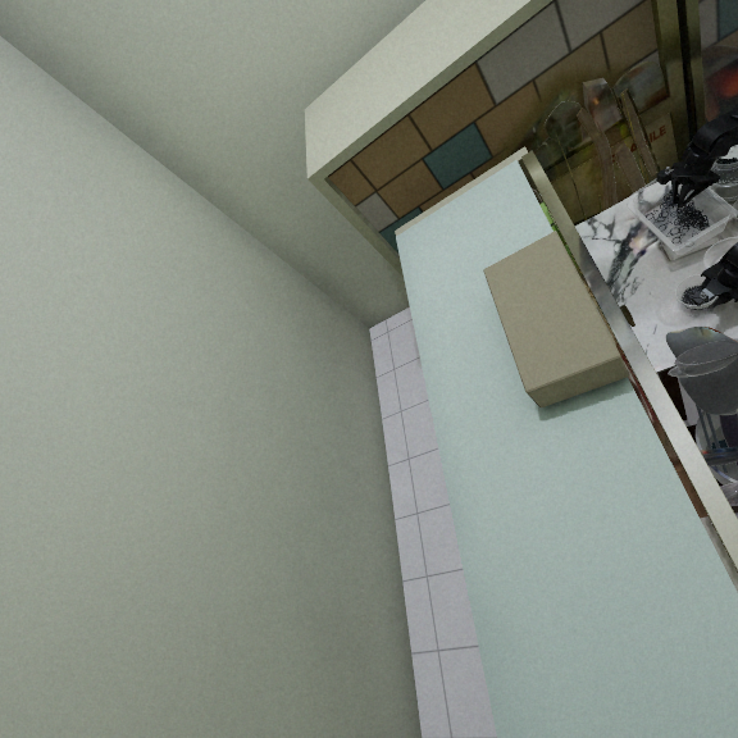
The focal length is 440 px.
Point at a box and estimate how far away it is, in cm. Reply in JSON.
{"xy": [538, 332], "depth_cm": 90.2}
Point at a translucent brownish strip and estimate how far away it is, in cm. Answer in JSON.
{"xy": [627, 159], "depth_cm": 140.0}
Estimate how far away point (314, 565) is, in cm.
167.2
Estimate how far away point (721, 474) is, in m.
1.240
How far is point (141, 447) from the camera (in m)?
1.295
